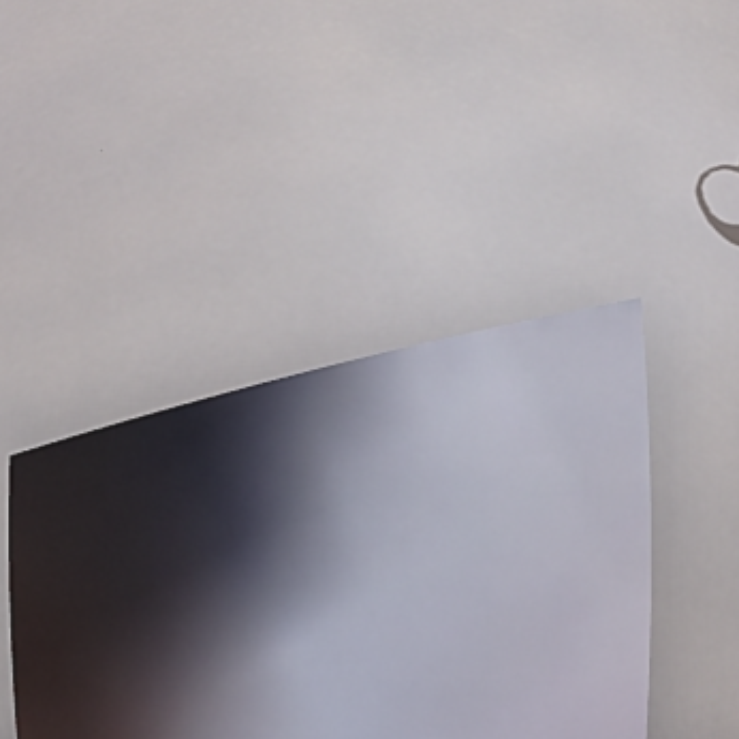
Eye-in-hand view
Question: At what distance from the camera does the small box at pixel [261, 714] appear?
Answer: around 6.1 centimeters

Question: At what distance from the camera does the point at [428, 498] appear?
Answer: around 6.7 centimeters

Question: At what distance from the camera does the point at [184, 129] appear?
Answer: around 13.5 centimeters

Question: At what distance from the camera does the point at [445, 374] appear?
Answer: around 7.0 centimeters

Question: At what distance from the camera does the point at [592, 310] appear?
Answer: around 7.2 centimeters

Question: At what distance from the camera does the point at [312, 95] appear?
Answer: around 13.8 centimeters

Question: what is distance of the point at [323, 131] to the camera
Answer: around 13.5 centimeters

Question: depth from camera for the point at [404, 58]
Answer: around 14.1 centimeters

